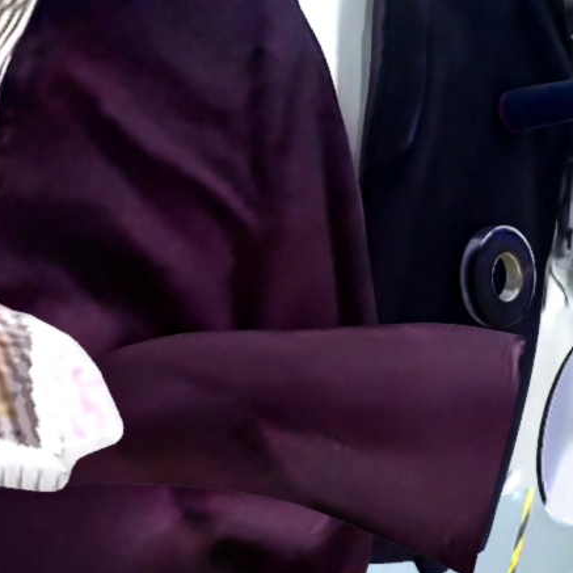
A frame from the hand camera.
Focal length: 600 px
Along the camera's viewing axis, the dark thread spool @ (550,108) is 458 mm out.
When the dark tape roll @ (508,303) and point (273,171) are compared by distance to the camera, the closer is point (273,171).
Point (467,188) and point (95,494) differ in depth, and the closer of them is point (95,494).
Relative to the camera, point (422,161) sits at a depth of 467 mm.
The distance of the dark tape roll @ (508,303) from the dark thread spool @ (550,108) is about 168 mm.
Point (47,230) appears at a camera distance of 335 mm.
